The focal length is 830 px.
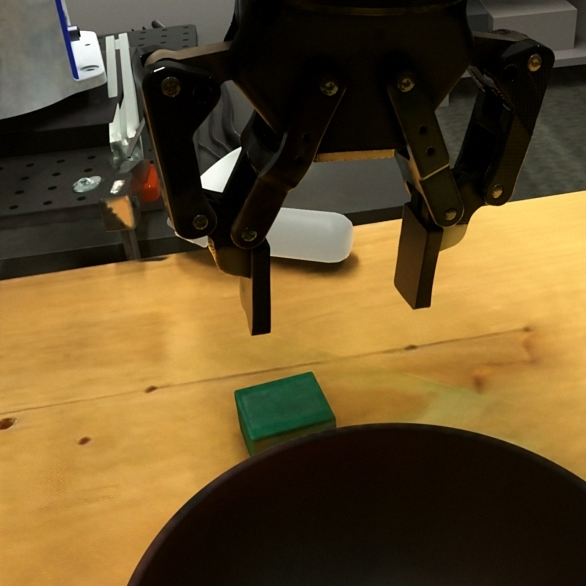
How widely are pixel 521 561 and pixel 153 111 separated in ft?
0.663

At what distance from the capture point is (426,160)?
0.283 meters

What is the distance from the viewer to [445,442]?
0.305 metres

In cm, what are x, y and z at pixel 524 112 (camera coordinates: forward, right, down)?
(28.9, 8.0, -6.3)

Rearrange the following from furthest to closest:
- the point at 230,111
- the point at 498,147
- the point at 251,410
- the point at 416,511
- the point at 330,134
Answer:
the point at 230,111 → the point at 251,410 → the point at 416,511 → the point at 498,147 → the point at 330,134

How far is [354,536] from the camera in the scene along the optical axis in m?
0.319

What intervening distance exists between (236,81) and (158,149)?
32 mm

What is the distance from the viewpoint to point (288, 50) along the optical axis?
0.256 m

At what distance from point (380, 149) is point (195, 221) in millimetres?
67

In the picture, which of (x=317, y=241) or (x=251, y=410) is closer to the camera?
(x=251, y=410)

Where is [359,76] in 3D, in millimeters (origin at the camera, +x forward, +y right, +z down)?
(267, 21, -70)

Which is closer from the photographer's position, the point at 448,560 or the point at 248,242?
the point at 248,242

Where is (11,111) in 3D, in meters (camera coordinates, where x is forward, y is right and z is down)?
(0.663, -0.225, -0.145)

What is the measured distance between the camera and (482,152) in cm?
31.9

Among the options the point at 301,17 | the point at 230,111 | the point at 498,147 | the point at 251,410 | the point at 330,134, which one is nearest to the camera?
the point at 301,17

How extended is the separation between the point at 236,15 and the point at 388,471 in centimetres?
17.2

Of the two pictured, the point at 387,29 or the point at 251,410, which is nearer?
the point at 387,29

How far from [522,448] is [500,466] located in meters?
0.011

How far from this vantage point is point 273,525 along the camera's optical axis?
30.9 cm

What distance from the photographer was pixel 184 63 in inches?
10.05

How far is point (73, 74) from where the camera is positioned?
695 millimetres

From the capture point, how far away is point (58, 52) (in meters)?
0.680
